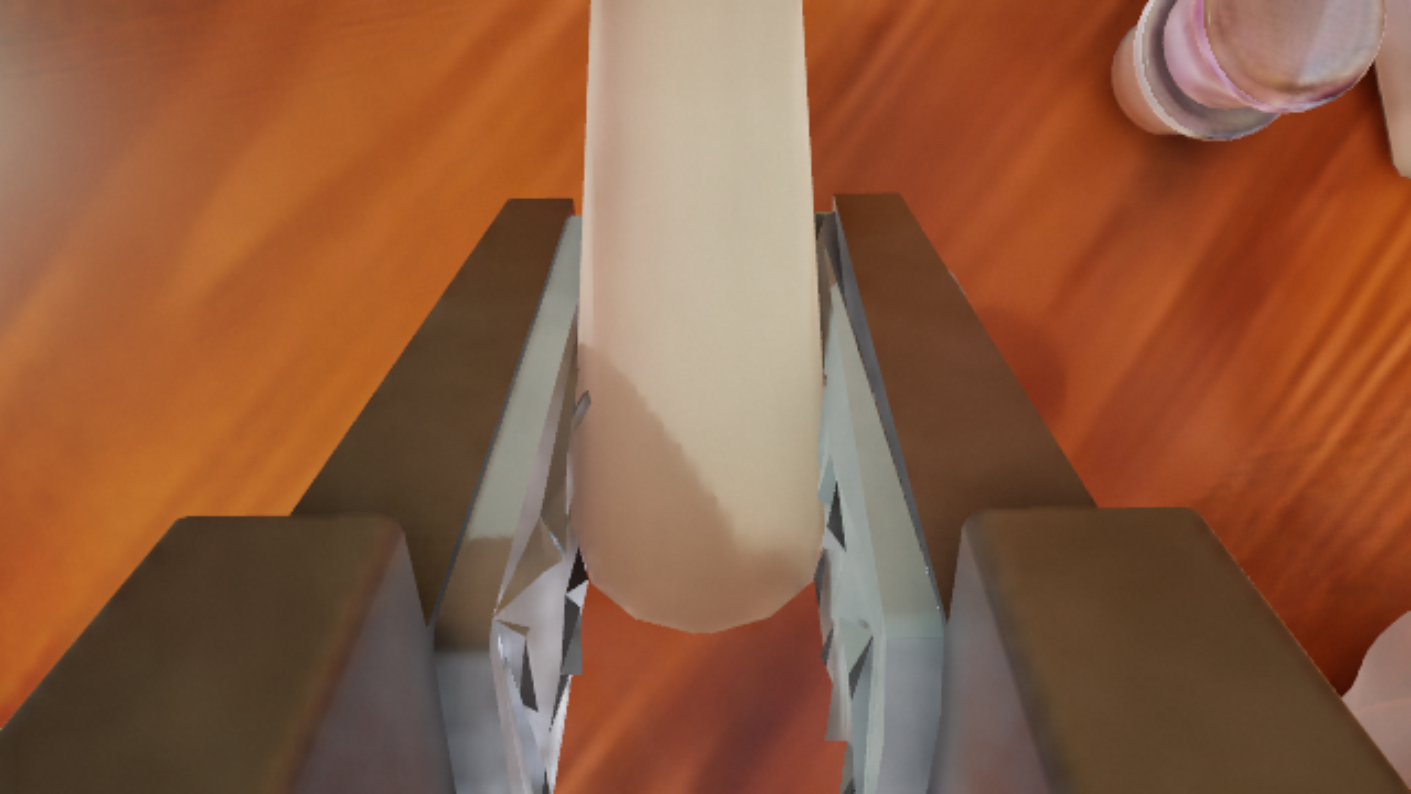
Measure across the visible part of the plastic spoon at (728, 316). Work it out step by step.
Actual span ~ 1.3 cm
Edges: (580, 316), (819, 316)
Apparent span = 819 - 580 = 239 px
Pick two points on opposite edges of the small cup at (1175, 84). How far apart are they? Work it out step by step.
Actual span ~ 3.6 cm
Edges: (1128, 33), (1227, 140)
Apparent span = sqrt((1227 - 1128)**2 + (140 - 33)**2) = 146 px
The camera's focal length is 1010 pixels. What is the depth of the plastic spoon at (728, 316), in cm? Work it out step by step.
Distance from the camera = focal length * actual span / apparent span = 1010 * 1.3 / 239 = 5.5 cm
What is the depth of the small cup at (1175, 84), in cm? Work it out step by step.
Distance from the camera = focal length * actual span / apparent span = 1010 * 3.6 / 146 = 24.9 cm
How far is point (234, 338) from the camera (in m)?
0.238
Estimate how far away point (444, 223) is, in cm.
24.1
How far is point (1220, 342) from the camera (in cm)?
26.5
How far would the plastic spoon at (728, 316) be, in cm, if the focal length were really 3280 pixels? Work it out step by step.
Distance from the camera = focal length * actual span / apparent span = 3280 * 1.3 / 239 = 17.8 cm
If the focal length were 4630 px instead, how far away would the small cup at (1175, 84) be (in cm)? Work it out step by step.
Distance from the camera = focal length * actual span / apparent span = 4630 * 3.6 / 146 = 114.2 cm
